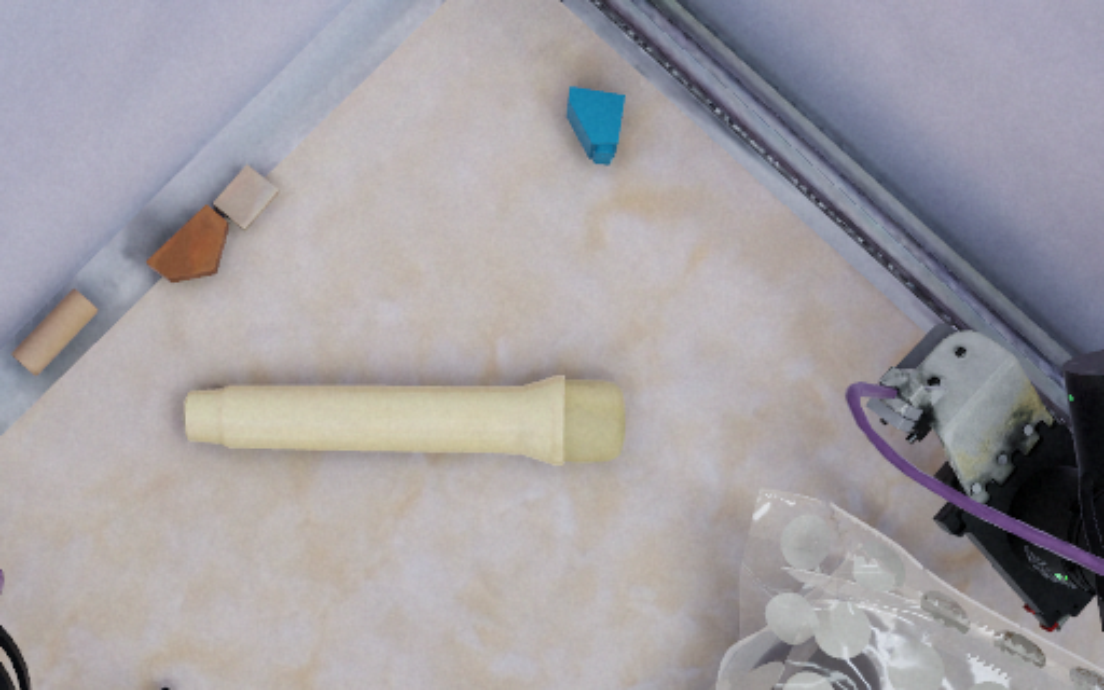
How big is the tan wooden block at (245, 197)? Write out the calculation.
Physical span ≈ 3.1 cm
Endpoints: (228, 218), (264, 176)
Apparent span = sqrt((264 - 228)^2 + (218 - 176)^2) = 55 px
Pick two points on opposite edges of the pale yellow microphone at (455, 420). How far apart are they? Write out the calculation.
Physical span ≈ 23.9 cm
Endpoints: (183, 420), (624, 420)
Apparent span = 624 - 183 = 441 px
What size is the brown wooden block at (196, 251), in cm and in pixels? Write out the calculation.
Physical span ≈ 4.7 cm
Endpoints: (167, 280), (228, 222)
Apparent span = sqrt((228 - 167)^2 + (280 - 222)^2) = 84 px
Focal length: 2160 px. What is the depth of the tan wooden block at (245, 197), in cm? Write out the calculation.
Distance from the camera = focal length * physical span / apparent span = 2160 * 3.1 / 55 = 121.7 cm
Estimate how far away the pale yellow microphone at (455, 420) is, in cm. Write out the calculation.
Distance from the camera = focal length * physical span / apparent span = 2160 * 23.9 / 441 = 117.1 cm
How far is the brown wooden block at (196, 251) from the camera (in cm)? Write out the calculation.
Distance from the camera = focal length * physical span / apparent span = 2160 * 4.7 / 84 = 120.9 cm
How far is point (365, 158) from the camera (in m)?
1.229
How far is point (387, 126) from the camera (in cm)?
123.3
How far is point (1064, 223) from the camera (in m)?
1.130
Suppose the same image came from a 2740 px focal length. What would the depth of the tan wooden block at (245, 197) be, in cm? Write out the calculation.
Distance from the camera = focal length * physical span / apparent span = 2740 * 3.1 / 55 = 154.4 cm
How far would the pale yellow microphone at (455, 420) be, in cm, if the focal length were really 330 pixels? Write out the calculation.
Distance from the camera = focal length * physical span / apparent span = 330 * 23.9 / 441 = 17.9 cm
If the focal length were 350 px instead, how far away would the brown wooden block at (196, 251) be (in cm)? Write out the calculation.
Distance from the camera = focal length * physical span / apparent span = 350 * 4.7 / 84 = 19.6 cm
